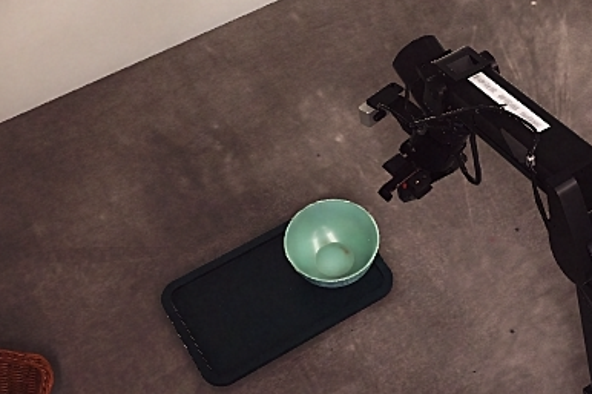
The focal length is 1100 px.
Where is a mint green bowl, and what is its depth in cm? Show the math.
Position in the image: (345, 230)
Opposite edges: (283, 243), (378, 243)
Size in pixels = 378 − 283 = 95 px
True size ≈ 12.1 cm
Depth = focal length × true size / size in pixels = 1100 × 12.1 / 95 = 140.1 cm
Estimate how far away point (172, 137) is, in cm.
155.6
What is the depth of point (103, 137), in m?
1.552
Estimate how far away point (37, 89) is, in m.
1.556
